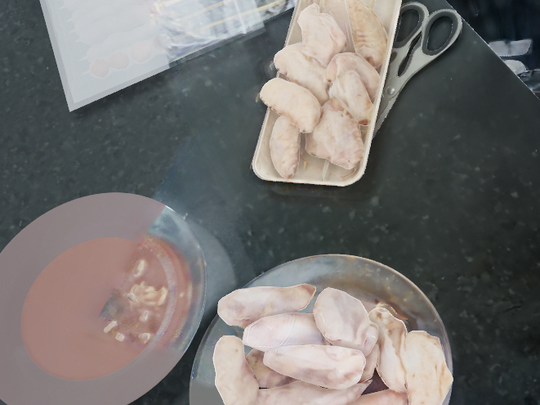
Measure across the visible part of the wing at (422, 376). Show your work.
Actual size ≈ 4.0 cm
Edges: (406, 376), (452, 377)
Size in pixels = √((452 − 406)² + (377 − 376)²) = 46 px
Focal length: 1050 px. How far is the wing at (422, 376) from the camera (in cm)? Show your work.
Depth = focal length × actual size / size in pixels = 1050 × 4.0 / 46 = 91.3 cm
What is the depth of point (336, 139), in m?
1.028
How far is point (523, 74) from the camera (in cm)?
155.6
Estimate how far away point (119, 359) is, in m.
0.972
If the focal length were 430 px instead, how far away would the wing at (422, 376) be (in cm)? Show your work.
Depth = focal length × actual size / size in pixels = 430 × 4.0 / 46 = 37.4 cm
